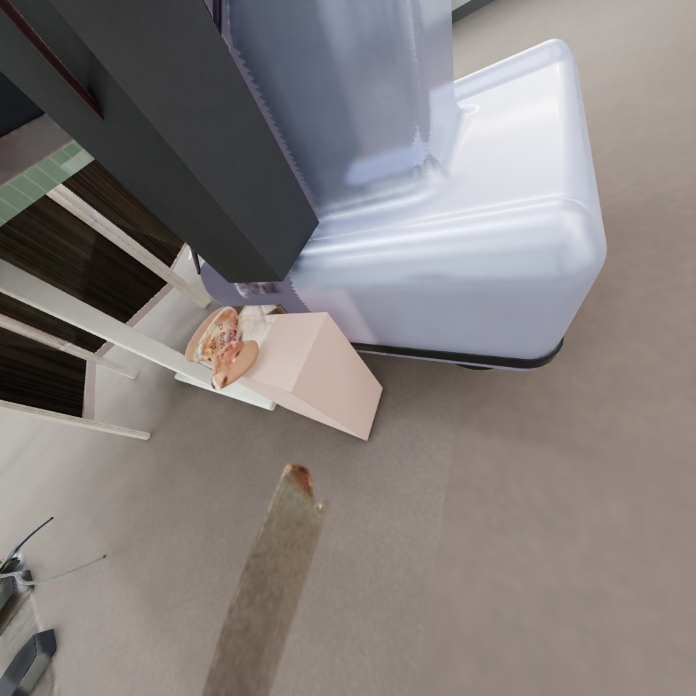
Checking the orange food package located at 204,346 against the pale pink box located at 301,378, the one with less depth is the pale pink box.
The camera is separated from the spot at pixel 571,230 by 225 millimeters.
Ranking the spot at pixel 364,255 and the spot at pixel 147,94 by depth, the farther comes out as the spot at pixel 364,255.
